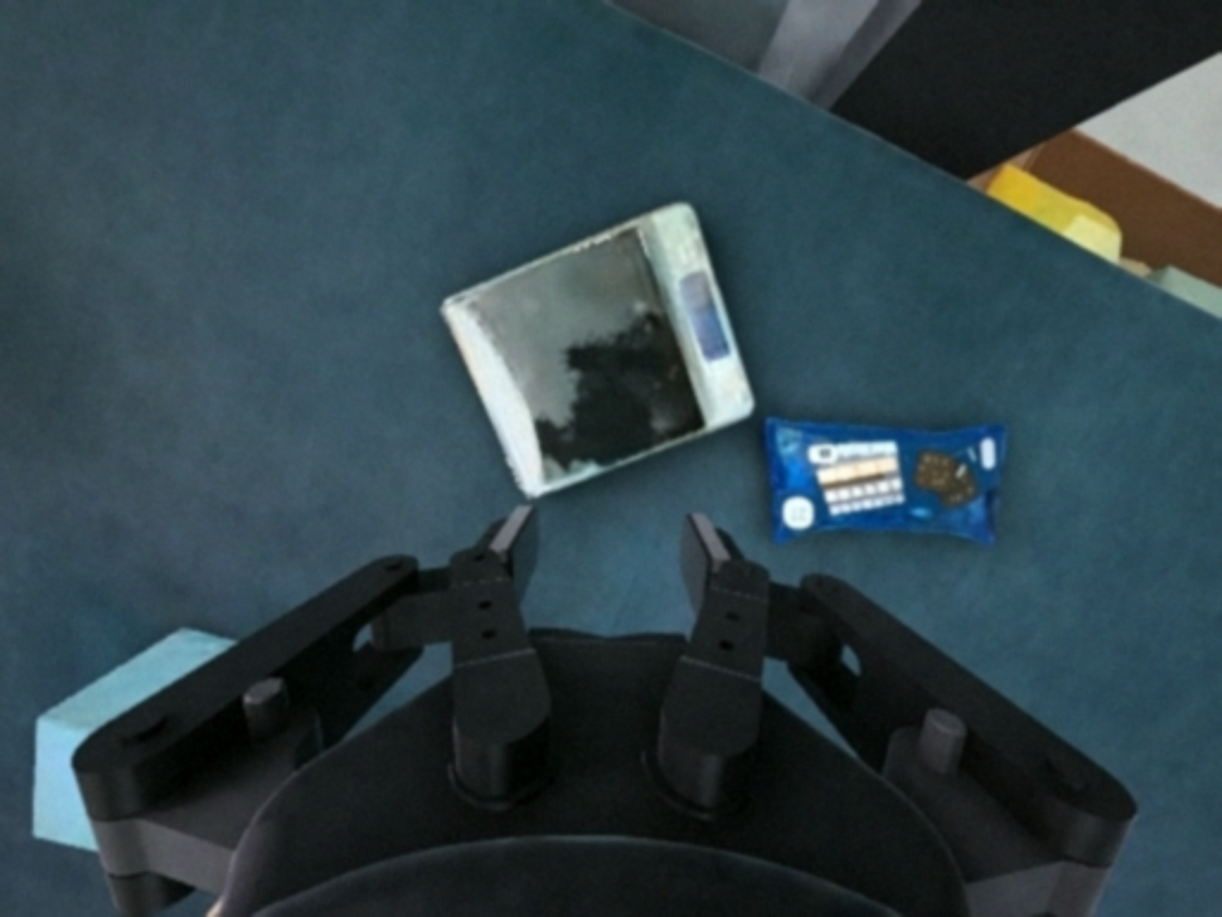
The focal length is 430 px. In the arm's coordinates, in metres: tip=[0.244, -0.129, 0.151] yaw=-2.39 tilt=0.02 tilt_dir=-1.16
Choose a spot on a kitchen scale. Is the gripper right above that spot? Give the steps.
Kitchen scale: pixel (602, 378)
Where the gripper would land: (610, 476)
Error right in the image ≈ -0.007 m
Error up in the image ≈ 0.053 m
Image right, in the arm's axes = (cos(yaw), sin(yaw)) = (cos(-2.39), sin(-2.39)) = (-0.731, -0.683)
Image up, in the arm's axes = (-sin(yaw), cos(yaw)) = (0.683, -0.731)
Move = error right * image right + error up * image up = -0.007 * (-0.731, -0.683) + 0.053 * (0.683, -0.731) = (0.041, -0.034) m
Goal = tip + move = (0.244, -0.129) + (0.041, -0.034) = (0.285, -0.163) m
Distance to move = sqrt(0.041^2 + (-0.034)^2) = 0.053 m
Lined up (within 0.02 m)? 0.053 >= 0.02, so no
